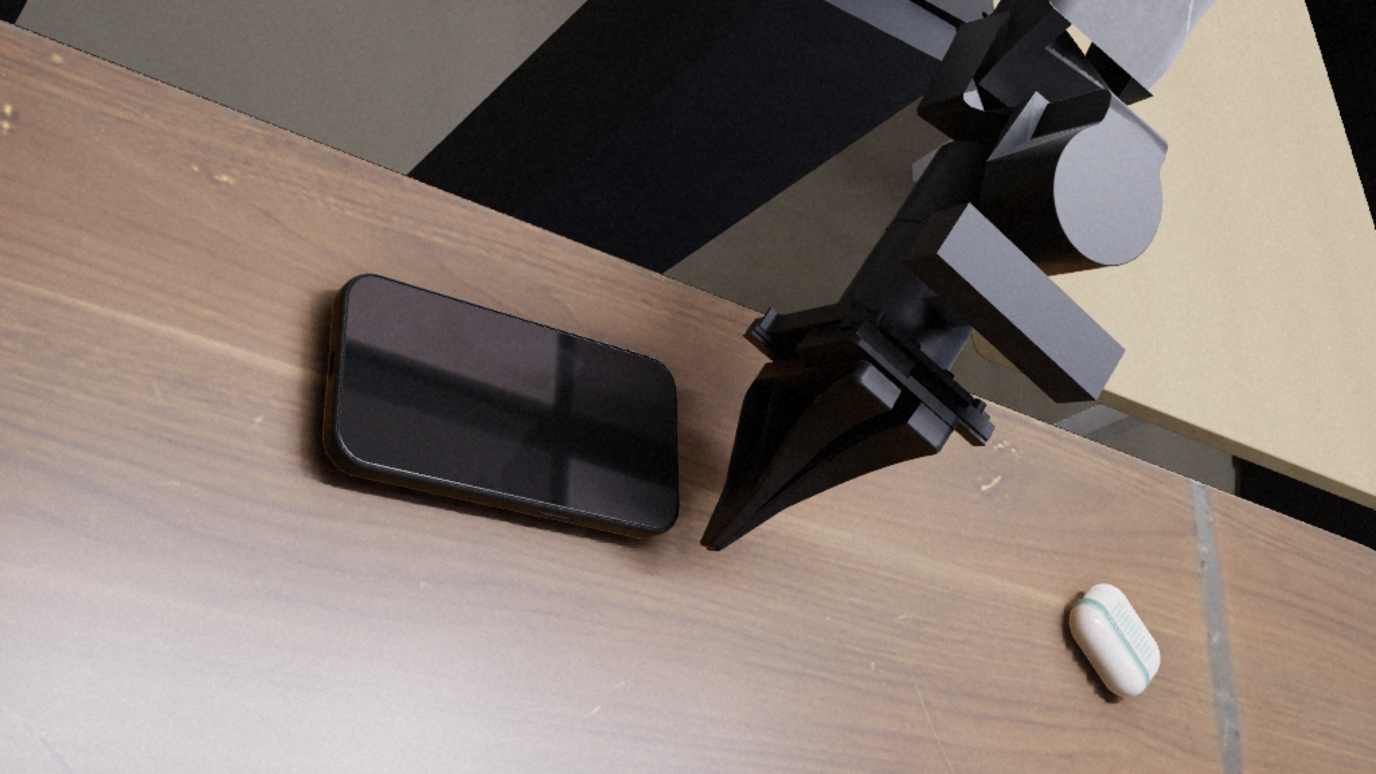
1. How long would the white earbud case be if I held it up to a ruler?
Roughly 2.4 inches.
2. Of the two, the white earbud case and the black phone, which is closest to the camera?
The closer one is the black phone.
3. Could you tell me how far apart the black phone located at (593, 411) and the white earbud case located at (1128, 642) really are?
Close to 13.9 inches.
